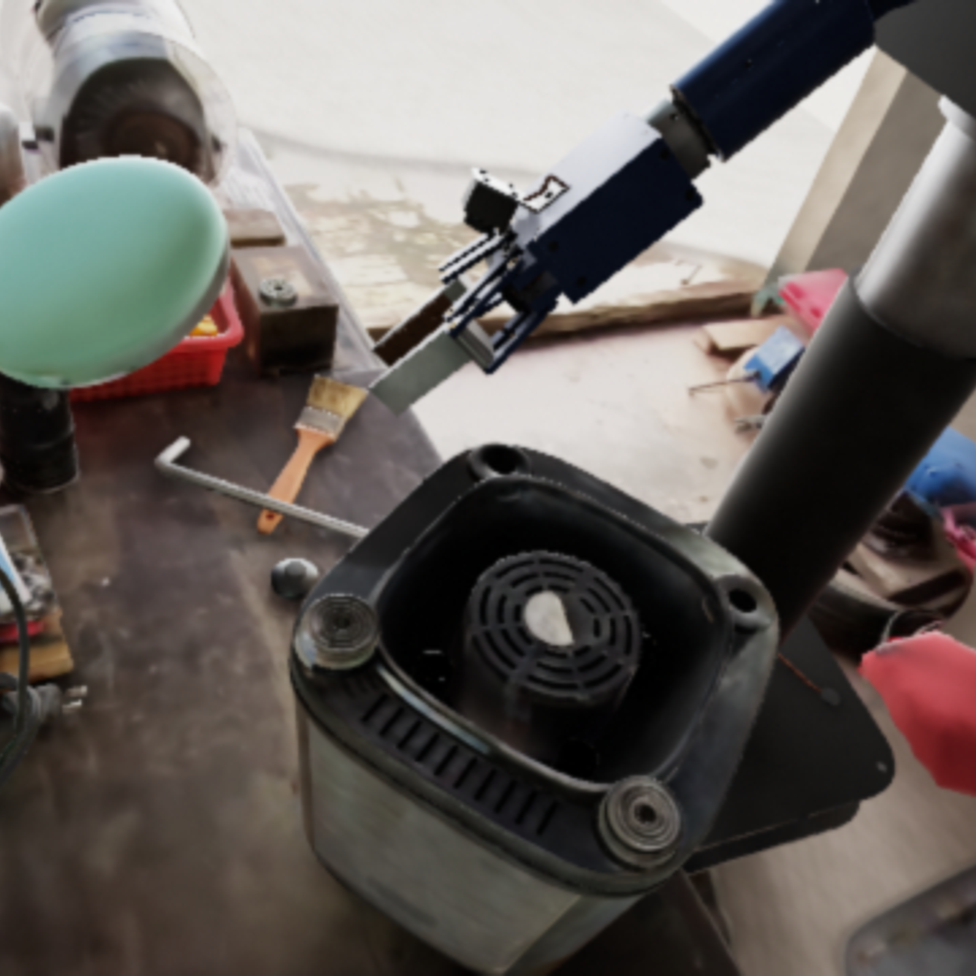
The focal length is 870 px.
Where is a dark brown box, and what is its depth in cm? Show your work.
Position in the image: (269, 326)
Edge pixels: (277, 247), (295, 373)
Span in pixels = √((295 - 277)² + (373 - 247)²) = 127 px
Actual span ≈ 12.6 cm
Distance from the camera = focal length · actual span / span in pixels = 870 · 12.6 / 127 = 86.3 cm
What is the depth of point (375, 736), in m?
0.368
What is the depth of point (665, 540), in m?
0.484
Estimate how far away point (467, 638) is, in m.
0.423
